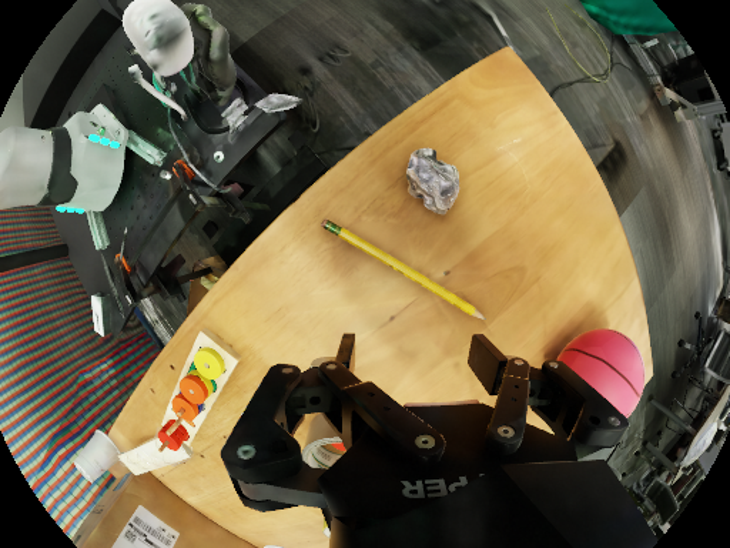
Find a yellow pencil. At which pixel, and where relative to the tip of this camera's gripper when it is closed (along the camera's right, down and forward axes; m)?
[456,300], offset (0.056, -0.018, 0.080)

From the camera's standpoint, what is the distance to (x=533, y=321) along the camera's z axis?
0.26 metres

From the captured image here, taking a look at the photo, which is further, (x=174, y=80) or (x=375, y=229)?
(x=174, y=80)

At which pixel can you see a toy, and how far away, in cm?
(191,413), 25.1 cm

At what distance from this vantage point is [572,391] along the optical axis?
85 mm

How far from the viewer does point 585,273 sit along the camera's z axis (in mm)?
247

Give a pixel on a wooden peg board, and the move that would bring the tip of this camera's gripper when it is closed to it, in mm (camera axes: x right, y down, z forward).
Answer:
(228, 354), offset (-173, 43, 89)

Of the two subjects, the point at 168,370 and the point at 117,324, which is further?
the point at 117,324

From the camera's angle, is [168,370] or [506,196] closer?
[506,196]

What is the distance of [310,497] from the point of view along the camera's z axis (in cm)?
5.7

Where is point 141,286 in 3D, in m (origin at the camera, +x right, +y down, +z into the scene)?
(-0.415, 0.023, 0.390)

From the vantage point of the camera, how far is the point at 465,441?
0.07 metres

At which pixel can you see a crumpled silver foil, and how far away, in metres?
(439,183), 0.209 metres

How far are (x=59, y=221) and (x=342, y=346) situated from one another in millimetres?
805

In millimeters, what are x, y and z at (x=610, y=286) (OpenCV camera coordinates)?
(315, 16, 250)

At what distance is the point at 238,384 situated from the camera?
0.28 meters

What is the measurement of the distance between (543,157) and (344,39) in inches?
46.69

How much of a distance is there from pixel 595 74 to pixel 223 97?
1.88 m

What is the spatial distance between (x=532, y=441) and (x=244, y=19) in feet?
5.61

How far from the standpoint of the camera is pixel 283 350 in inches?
10.50

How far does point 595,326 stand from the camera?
261mm

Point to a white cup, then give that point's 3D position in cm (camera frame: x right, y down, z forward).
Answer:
(109, 448), at (-54.6, 37.3, 30.9)
